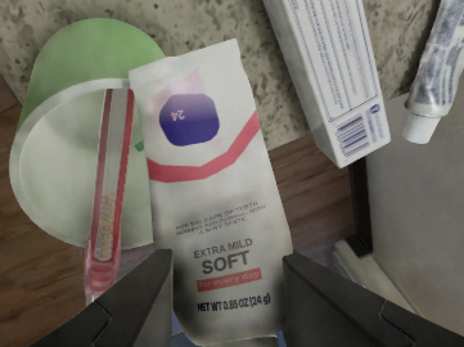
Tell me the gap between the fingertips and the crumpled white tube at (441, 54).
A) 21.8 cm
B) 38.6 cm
A
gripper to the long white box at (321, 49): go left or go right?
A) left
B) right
B
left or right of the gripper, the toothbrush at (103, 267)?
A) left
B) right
A
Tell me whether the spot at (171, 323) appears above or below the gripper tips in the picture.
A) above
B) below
B
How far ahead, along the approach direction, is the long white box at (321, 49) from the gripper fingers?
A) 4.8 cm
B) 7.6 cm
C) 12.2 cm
C
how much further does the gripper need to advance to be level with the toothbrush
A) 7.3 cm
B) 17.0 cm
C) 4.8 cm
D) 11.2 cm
C
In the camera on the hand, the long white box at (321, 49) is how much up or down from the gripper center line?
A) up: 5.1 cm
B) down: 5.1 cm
A
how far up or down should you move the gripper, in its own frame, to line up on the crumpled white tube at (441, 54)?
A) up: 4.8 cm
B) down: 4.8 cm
A
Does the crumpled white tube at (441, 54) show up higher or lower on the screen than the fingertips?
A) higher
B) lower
A
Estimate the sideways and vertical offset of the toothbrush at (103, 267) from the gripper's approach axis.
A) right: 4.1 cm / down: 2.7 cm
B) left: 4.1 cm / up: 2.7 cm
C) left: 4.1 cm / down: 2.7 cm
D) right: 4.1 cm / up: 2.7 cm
C
